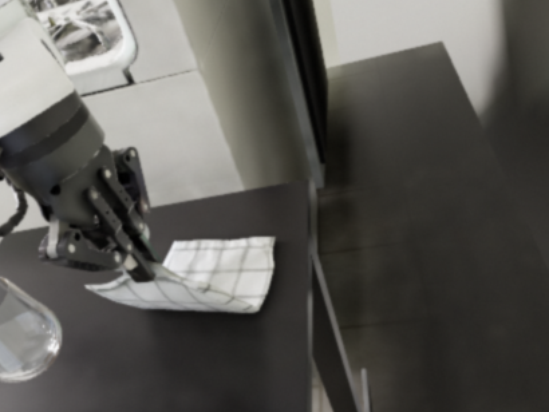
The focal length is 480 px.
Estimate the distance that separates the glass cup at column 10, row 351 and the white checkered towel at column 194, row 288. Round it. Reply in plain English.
About 21 centimetres.
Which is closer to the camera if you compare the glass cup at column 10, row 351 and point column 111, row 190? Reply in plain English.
Point column 111, row 190 is closer to the camera.
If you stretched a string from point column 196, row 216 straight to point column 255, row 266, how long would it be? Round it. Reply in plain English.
Roughly 15 centimetres in a straight line.
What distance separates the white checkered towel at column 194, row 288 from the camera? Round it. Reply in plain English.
Close to 42 centimetres.
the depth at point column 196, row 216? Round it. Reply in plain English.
The depth is 66 centimetres.
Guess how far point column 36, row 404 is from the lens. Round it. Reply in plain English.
Close to 48 centimetres.
